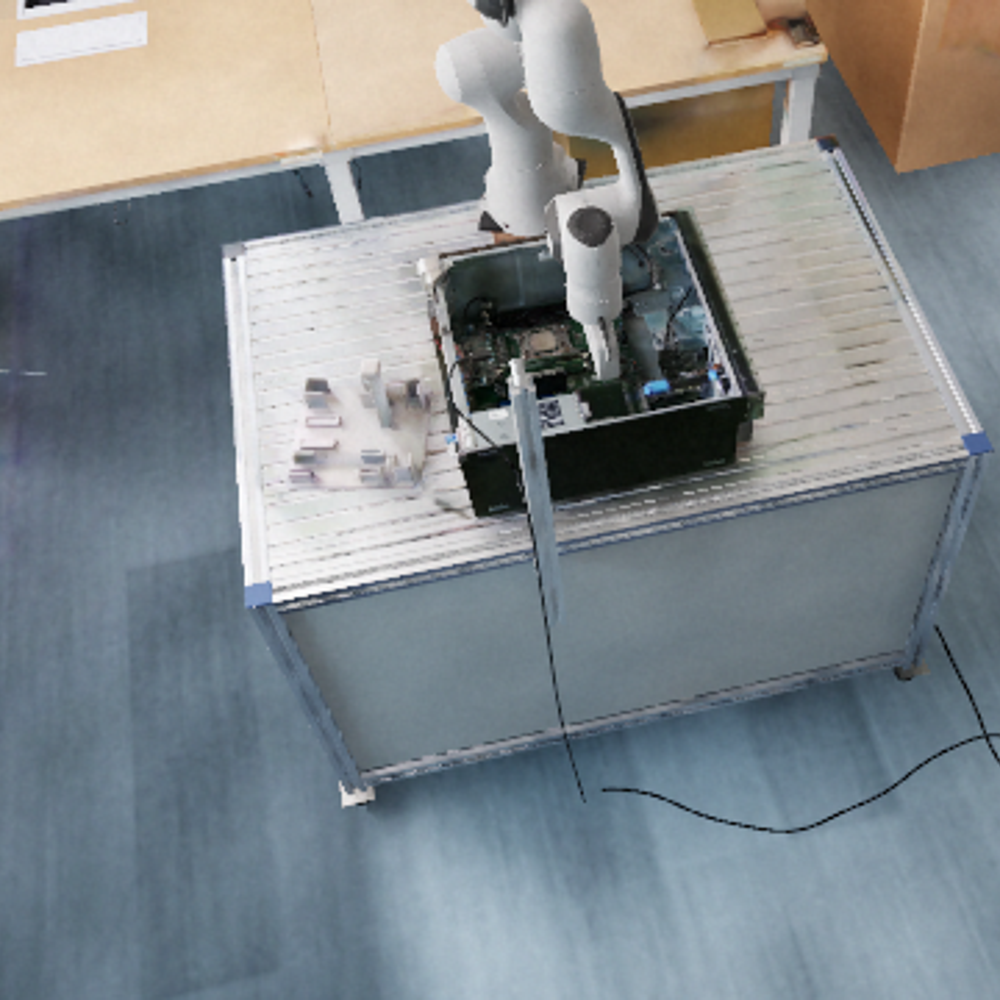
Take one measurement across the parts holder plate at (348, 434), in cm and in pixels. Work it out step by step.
Physical size ~ 21.0 cm
Edges: (353, 488), (368, 358)
Apparent size = sqrt((368 - 353)**2 + (488 - 358)**2) = 131 px
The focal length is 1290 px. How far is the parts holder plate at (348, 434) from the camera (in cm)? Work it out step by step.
Depth = focal length * physical size / apparent size = 1290 * 21.0 / 131 = 206.8 cm
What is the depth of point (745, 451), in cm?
209.4
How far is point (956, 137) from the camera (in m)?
3.65
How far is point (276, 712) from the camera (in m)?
2.73
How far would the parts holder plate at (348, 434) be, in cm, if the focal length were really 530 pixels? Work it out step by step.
Depth = focal length * physical size / apparent size = 530 * 21.0 / 131 = 85.0 cm
